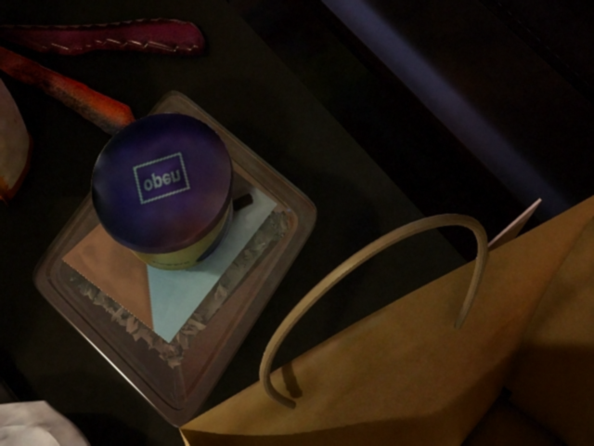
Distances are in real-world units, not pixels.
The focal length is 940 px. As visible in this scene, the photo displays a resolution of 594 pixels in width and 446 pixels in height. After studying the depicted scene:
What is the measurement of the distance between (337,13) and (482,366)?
71.9 centimetres

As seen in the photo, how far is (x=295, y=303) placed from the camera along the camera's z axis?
695 mm

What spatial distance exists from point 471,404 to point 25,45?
19.14 inches

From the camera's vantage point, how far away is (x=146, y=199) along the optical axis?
1.961 ft

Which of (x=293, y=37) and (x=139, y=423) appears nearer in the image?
(x=139, y=423)

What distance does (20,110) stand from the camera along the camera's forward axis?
2.568ft

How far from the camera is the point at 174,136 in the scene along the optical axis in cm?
61.7

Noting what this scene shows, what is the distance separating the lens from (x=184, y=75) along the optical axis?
2.589 feet

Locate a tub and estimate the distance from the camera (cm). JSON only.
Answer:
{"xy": [151, 209], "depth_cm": 59.4}

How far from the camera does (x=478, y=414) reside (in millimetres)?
629

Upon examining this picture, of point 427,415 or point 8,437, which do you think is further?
point 8,437

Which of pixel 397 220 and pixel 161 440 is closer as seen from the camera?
pixel 161 440

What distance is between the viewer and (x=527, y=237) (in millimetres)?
423

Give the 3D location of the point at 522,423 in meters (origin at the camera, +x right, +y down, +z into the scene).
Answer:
(0.155, 0.138, 0.646)

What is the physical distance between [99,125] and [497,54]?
569 mm

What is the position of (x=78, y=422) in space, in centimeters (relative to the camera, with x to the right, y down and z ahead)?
(-15.5, 14.1, 66.4)

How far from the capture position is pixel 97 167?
2.000 ft

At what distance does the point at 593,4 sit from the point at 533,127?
20.0 cm
